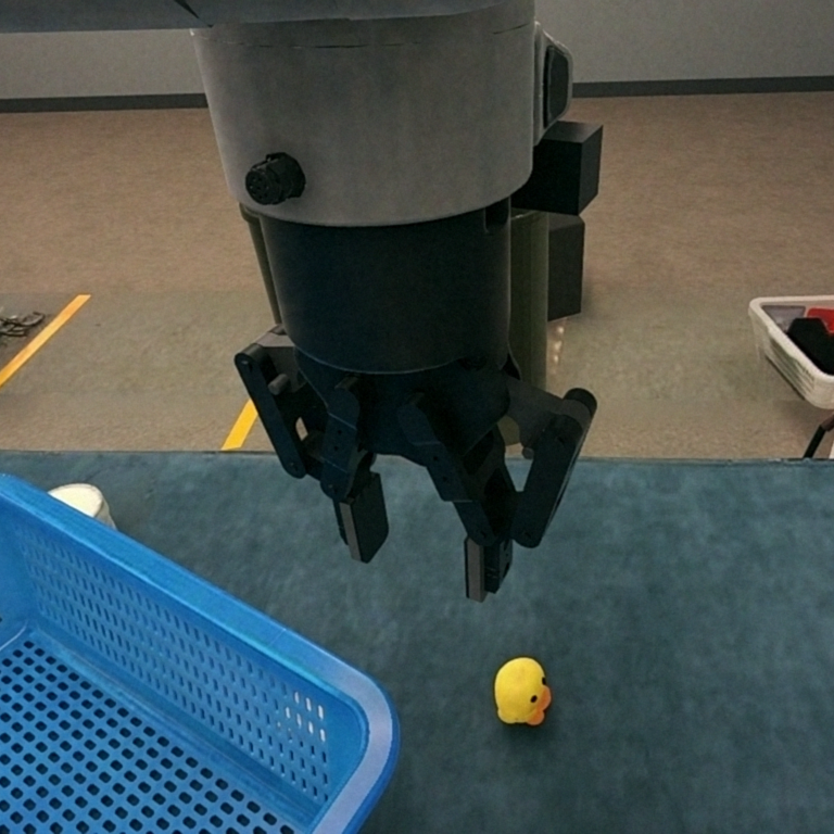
depth reading for the blue basket seen at column 22, row 552: 43.3 centimetres
distance between the small yellow toy duckling seen at column 525, row 689 and the blue basket seen at column 22, row 552: 32.1 centimetres
gripper opening for the small yellow toy duckling seen at column 525, row 689: 3.1 centimetres
